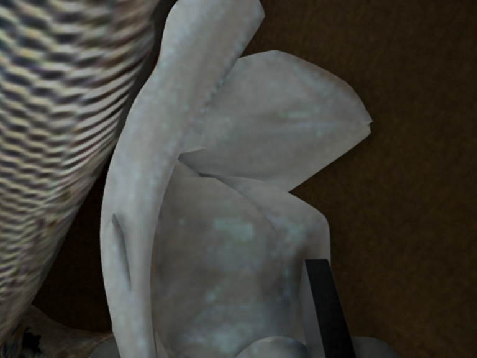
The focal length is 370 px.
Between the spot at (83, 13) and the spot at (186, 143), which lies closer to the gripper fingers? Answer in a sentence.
The spot at (186, 143) is nearer.
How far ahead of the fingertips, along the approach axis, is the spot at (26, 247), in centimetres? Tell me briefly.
Still 5.5 cm.
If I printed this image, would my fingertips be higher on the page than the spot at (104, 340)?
Yes.
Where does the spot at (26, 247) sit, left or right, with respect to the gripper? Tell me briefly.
Hmm, left.
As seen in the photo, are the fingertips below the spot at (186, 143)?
Yes.
